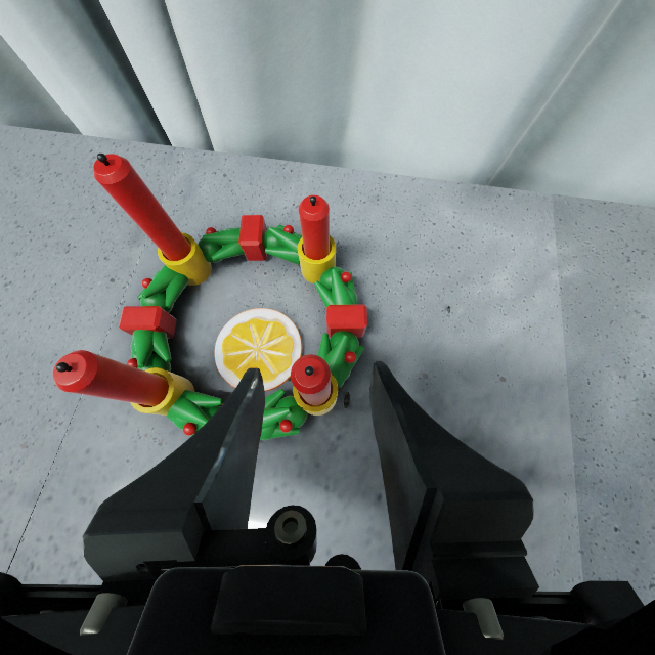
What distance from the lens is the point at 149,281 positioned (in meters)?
0.20

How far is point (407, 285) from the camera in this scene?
21.7 cm

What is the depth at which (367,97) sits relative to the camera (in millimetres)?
265

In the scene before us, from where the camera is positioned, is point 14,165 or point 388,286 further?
point 14,165

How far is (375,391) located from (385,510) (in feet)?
0.30

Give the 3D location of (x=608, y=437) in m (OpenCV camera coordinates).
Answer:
(0.165, 0.065, 0.183)

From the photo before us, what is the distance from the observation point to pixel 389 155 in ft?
0.97

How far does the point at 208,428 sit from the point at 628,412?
0.24 metres

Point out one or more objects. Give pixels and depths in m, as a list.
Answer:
- wreath [285, 242]: 0.203 m
- candle [310, 368]: 0.118 m

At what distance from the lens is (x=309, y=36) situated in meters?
0.21

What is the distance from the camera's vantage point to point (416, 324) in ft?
0.68

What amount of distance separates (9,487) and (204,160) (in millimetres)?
254

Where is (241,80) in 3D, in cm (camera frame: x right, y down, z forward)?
(-5.9, -16.9, 21.3)

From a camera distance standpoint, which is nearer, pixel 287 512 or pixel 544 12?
pixel 287 512

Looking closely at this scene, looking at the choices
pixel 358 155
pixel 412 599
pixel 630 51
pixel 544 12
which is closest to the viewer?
pixel 412 599

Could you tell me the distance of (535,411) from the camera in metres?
0.19

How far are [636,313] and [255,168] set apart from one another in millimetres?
294

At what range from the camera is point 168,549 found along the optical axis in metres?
0.06
